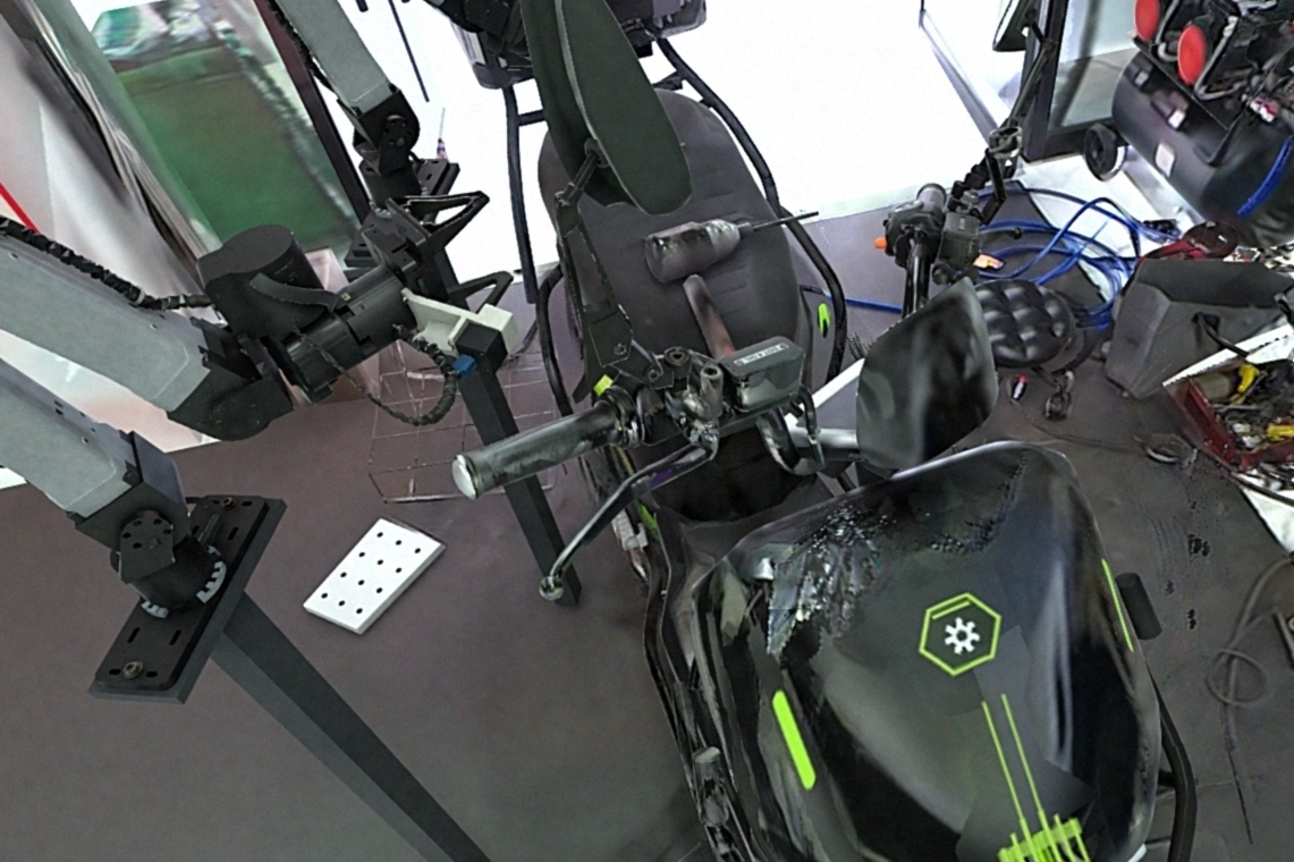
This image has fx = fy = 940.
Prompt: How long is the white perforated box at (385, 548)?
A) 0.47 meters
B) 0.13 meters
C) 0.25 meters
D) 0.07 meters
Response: C

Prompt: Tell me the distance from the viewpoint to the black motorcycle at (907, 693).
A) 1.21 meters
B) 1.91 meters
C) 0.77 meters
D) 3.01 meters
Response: C

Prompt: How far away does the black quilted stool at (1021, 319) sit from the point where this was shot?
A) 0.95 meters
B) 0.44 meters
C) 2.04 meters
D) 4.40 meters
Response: C

